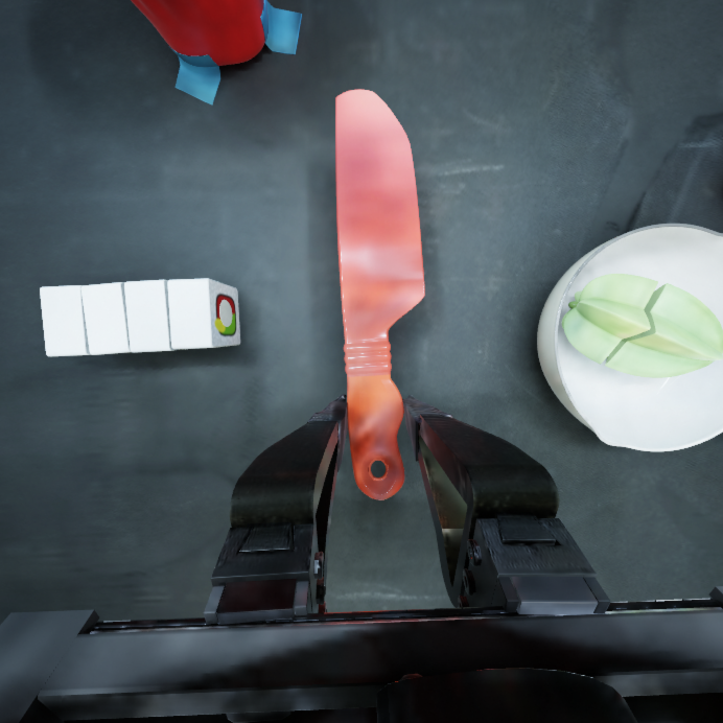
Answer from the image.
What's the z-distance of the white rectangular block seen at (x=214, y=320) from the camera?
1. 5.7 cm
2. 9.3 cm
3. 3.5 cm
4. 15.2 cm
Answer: 4. 15.2 cm
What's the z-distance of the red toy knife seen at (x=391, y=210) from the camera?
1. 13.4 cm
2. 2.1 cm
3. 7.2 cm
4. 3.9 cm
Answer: 1. 13.4 cm
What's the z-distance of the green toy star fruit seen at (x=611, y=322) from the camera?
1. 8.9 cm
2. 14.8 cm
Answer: 2. 14.8 cm
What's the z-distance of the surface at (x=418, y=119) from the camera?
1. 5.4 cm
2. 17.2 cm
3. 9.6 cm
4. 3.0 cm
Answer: 2. 17.2 cm
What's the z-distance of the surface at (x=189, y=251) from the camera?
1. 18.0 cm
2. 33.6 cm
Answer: 1. 18.0 cm
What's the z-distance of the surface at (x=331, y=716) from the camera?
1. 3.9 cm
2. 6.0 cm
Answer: 2. 6.0 cm
